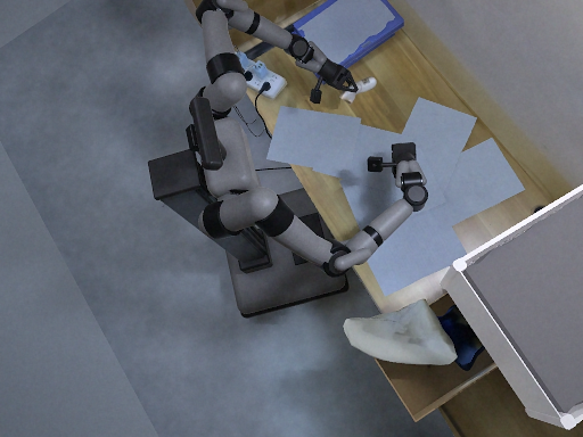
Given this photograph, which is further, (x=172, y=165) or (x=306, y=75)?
(x=306, y=75)

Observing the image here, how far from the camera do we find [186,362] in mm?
2591

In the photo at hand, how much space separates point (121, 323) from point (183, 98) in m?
1.165

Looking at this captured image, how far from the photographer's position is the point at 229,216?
1.372 meters

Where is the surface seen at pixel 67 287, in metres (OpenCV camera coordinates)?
(-1.084, 0.334, 2.773)

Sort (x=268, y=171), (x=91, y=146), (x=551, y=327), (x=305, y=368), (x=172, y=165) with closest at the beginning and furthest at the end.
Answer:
1. (x=551, y=327)
2. (x=172, y=165)
3. (x=305, y=368)
4. (x=268, y=171)
5. (x=91, y=146)

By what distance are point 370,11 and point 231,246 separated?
97.2 cm

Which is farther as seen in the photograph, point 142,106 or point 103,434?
point 142,106

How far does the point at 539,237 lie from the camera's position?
1.257 m

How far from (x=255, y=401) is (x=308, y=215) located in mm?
844

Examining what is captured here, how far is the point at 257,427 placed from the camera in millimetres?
2472

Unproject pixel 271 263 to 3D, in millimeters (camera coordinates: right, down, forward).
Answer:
(-83, 188, 2395)

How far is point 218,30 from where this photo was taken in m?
1.465

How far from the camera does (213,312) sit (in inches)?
103.54

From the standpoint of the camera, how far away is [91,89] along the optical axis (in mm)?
3037

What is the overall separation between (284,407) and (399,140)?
1269 millimetres

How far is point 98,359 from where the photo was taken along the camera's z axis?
2659mm
